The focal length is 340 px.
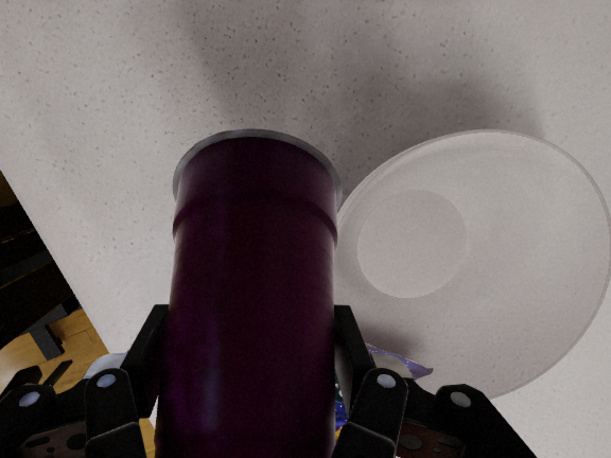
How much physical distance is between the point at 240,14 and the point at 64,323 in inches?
52.62

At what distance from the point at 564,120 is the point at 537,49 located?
6.6 centimetres

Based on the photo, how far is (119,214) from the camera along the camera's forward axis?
285mm

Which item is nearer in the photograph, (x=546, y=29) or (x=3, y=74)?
(x=3, y=74)

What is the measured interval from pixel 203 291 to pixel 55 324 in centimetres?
141.5

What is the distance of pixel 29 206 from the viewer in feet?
0.892

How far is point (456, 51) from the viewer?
0.976ft

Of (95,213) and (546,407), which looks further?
(546,407)

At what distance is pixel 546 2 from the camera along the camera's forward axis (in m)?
0.300

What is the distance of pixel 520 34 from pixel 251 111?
23.0cm

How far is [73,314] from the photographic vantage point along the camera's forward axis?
1156 mm

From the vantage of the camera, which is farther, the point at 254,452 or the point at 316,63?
the point at 316,63

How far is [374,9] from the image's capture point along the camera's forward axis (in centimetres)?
28.0

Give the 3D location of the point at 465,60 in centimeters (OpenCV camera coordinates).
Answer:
(13.0, -14.0, 30.0)

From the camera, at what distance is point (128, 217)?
28.7 centimetres

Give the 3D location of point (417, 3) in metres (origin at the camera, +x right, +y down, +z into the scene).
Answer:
(0.087, -0.181, 0.284)

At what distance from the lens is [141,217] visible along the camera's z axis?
0.948 feet
